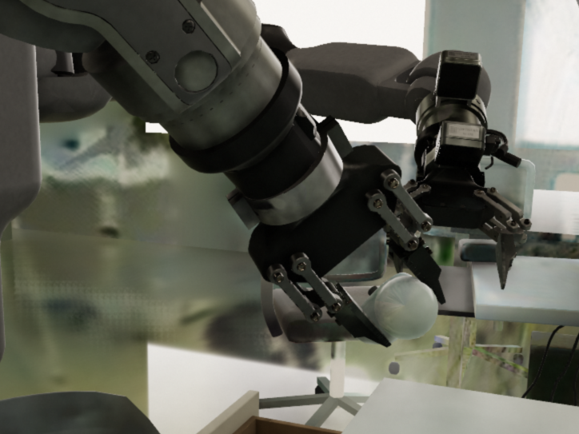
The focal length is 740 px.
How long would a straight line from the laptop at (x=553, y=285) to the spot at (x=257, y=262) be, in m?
Roughly 0.863 m
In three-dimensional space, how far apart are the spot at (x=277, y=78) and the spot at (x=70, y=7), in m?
Roughly 0.104 m
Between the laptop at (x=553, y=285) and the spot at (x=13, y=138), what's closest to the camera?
The spot at (x=13, y=138)
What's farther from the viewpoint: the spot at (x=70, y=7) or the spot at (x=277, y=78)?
The spot at (x=277, y=78)
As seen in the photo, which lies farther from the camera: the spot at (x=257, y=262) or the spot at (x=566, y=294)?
The spot at (x=566, y=294)
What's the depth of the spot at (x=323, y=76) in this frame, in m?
Roughly 0.918 m
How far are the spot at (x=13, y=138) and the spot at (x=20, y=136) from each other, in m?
Roughly 0.009 m
